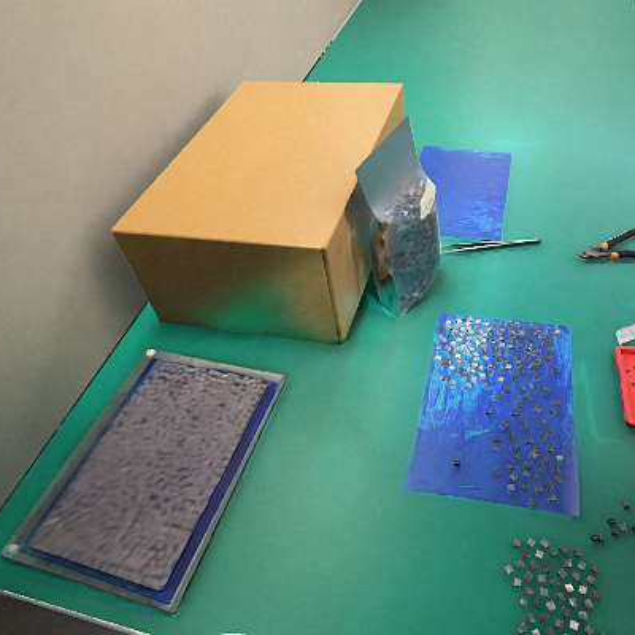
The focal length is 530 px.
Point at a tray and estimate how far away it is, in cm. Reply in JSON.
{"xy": [89, 438], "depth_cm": 57.3}
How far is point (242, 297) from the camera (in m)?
0.61
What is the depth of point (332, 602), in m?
0.44
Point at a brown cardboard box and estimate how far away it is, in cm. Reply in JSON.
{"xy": [280, 211], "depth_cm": 57.3}
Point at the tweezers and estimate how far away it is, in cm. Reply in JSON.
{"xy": [488, 248], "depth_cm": 72.0}
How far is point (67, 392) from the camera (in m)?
0.60
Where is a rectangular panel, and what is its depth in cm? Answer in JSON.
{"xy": [162, 457], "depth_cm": 54.0}
